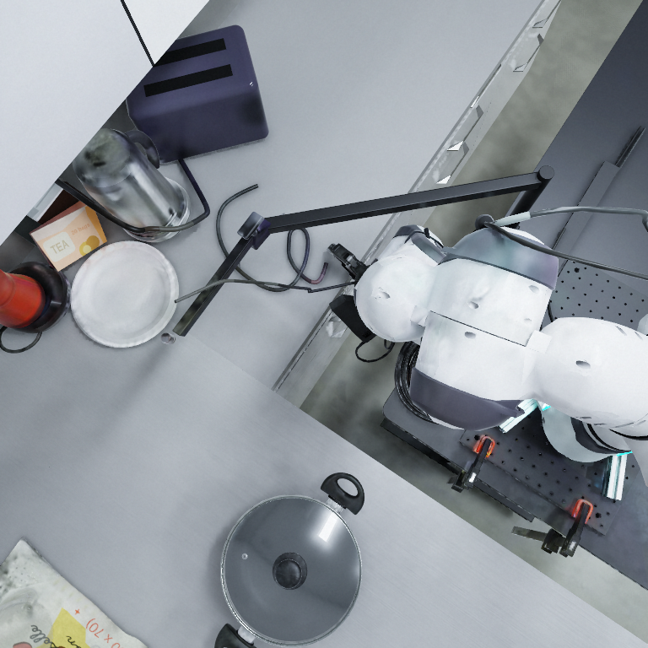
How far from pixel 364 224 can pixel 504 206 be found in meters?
1.195

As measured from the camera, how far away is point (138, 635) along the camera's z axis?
1051 millimetres

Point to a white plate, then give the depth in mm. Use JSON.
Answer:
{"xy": [134, 295], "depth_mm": 1216}

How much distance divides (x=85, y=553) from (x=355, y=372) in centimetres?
118.1

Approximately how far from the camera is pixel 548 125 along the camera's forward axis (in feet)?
7.548

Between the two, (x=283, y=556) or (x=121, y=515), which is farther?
(x=121, y=515)

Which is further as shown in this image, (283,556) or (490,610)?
(490,610)

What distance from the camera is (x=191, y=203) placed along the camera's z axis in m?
1.268

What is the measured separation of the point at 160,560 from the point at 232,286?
0.572 meters

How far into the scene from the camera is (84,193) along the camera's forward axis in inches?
50.57

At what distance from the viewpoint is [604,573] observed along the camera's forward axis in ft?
6.166

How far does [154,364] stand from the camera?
1.179m

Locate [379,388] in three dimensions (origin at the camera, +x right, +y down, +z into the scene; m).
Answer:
(0.205, 0.240, 2.062)

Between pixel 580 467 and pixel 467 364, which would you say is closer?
pixel 467 364

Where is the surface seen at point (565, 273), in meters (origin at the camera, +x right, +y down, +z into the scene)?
(0.497, -0.103, 1.142)

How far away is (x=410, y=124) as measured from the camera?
4.250ft

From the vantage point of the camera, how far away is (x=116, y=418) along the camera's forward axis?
1.154 m

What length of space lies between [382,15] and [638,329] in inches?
40.55
